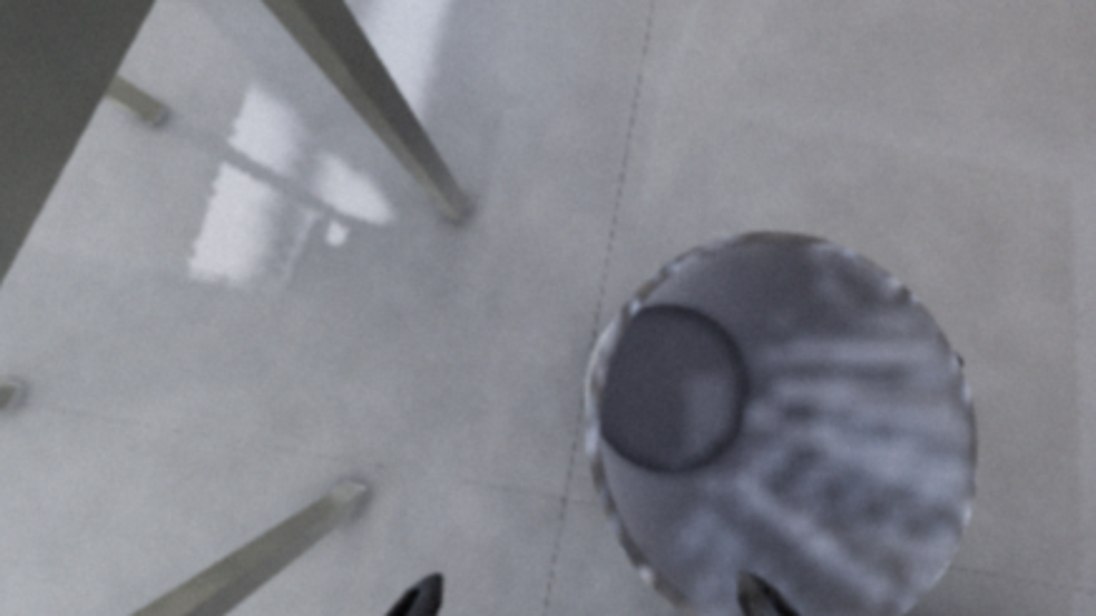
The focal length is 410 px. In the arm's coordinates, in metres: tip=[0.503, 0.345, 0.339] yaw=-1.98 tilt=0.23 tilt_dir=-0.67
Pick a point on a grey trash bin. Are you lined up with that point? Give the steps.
Grey trash bin: at (828, 393)
Going straight down, the gripper lands at: (563, 416)
Error right in the image ≈ 0.218 m
Error up in the image ≈ 0.039 m
Image right, in the arm's axes = (cos(yaw), sin(yaw)) = (cos(-1.98), sin(-1.98)) = (-0.398, -0.917)
Image up, in the arm's axes = (-sin(yaw), cos(yaw)) = (0.917, -0.398)
Move = error right * image right + error up * image up = 0.218 * (-0.398, -0.917) + 0.039 * (0.917, -0.398) = (-0.051, -0.215) m
New position = tip + move = (0.503, 0.345) + (-0.051, -0.215) = (0.452, 0.130) m
Distance to move = sqrt((-0.051)^2 + (-0.215)^2) = 0.221 m
Lined up (within 0.02 m)? 0.221 >= 0.02, so no
